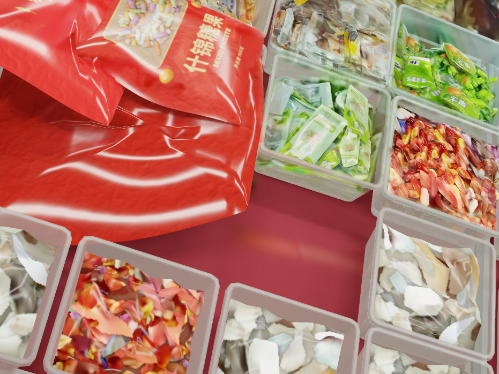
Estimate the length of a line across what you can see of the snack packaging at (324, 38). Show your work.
True size ≈ 10.2 cm
Endpoints: (305, 31), (344, 46)
Apparent size = √((344 − 305)² + (46 − 31)²) = 42 px
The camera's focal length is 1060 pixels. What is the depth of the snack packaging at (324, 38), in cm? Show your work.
Distance from the camera = focal length × true size / apparent size = 1060 × 10.2 / 42 = 257.4 cm
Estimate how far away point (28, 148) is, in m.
2.159
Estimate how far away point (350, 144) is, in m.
2.398
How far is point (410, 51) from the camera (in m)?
2.710
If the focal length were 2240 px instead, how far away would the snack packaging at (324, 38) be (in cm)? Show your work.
Distance from the camera = focal length × true size / apparent size = 2240 × 10.2 / 42 = 544.0 cm
